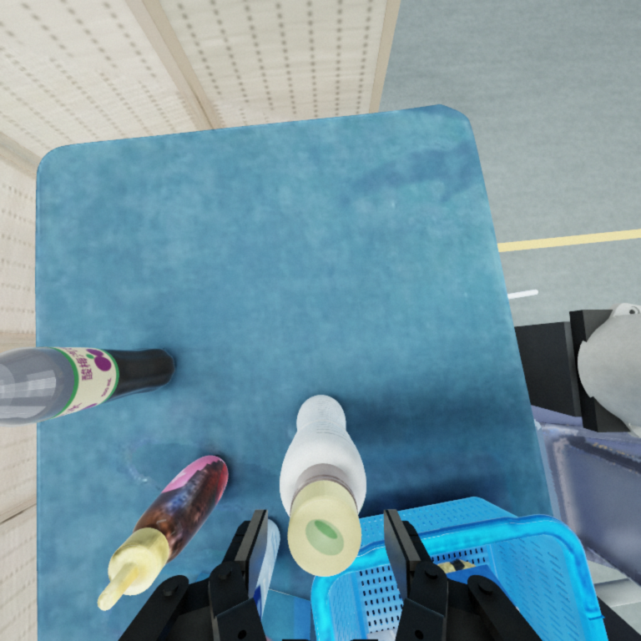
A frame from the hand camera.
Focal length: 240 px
Along the viewing direction, how far away is the white drink bottle seen at (x=320, y=422)? Measure in centimeters. Round it. Tell me briefly.
Approximately 23 centimeters.
Please report the distance between the lens and the brown syrup bottle seen at (x=174, y=515). Measure in centimeters. Round it. Tell me briefly.
23 centimeters or so.
What's the camera's distance to the soda bottle seen at (x=58, y=381)? Measure in centimeters. Round it. Answer in a sentence.
The soda bottle seen at (x=58, y=381) sits about 19 centimeters away.
Checking: how far is the white drink bottle seen at (x=320, y=422) from pixel (x=219, y=298)? Measure in centimeters. Round it. Tell me briefly.
Somewhere around 25 centimeters.
What depth would a depth sensor at the camera report for pixel (x=219, y=298)? Measure in centimeters. Round it. Tell me briefly.
Somewhere near 37 centimeters.
how far the brown syrup bottle seen at (x=174, y=515) from the soda bottle seen at (x=58, y=381)
Measure in centimeters. Round it. Answer in a sentence.
My estimate is 16 centimeters.
